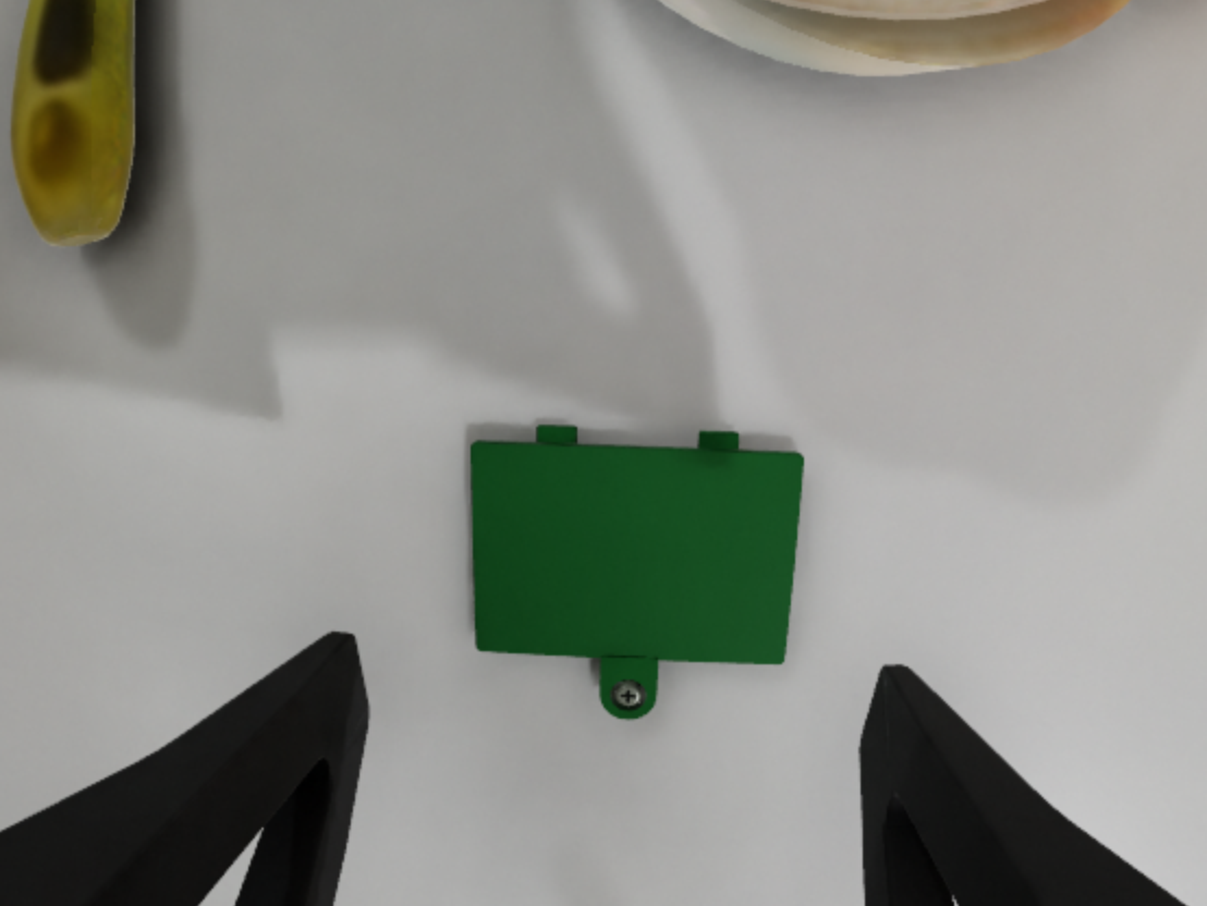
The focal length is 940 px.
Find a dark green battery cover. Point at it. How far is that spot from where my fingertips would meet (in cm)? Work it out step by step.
Where the fingertips would meet: pixel (614, 692), depth ≈ 10.6 cm
Dark green battery cover: pixel (691, 530), depth ≈ 13.2 cm
Forward = object depth - fingertip depth = 13.2 - 10.6 = 2.6 cm
Right of the fingertips ≈ 1.1 cm
Down from the fingertips ≈ -1.8 cm
Straight-line distance = √(forward² + right² + down²) = √(2.6² + 1.1² + (-1.8)²) = 3.3 cm
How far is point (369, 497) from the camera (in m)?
0.137
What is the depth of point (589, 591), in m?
0.136
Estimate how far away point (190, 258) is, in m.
0.128
